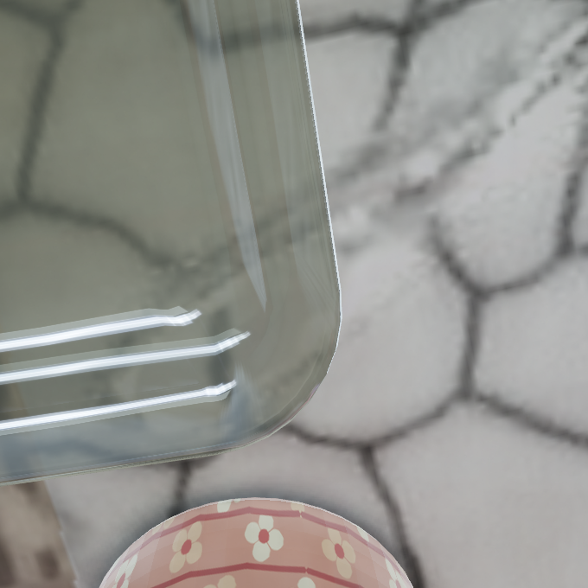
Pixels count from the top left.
lens-to-small round pink tin at (x=333, y=560) distance: 11.0 centimetres
d(the spot at pixel (x=178, y=541), the small round pink tin at (x=333, y=560)): 1.8 centimetres
the spot at pixel (x=450, y=508) distance to camera: 12.5 centimetres
